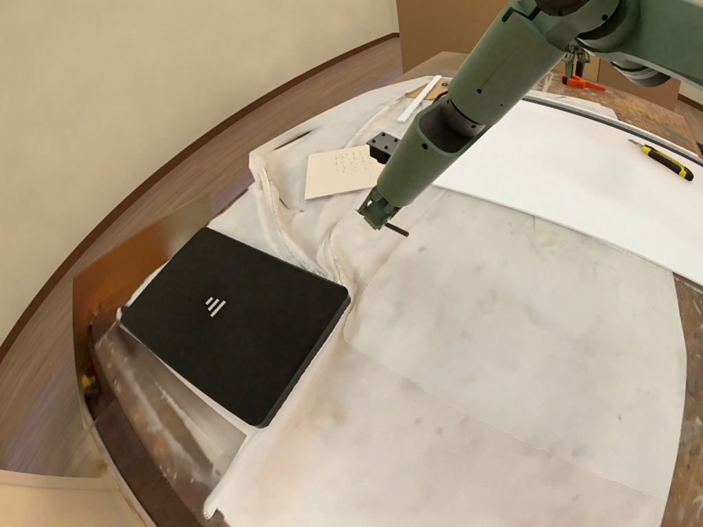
The distance between the lens and the surface at (x=431, y=447) is 11.1 inches.
The distance between the lens and the surface at (x=174, y=267) is 18.9 inches.
The distance between the lens and the surface at (x=408, y=438) is 11.6 inches.
The distance between the lens and the black rectangular slab at pixel (x=242, y=360) is 13.8 inches.
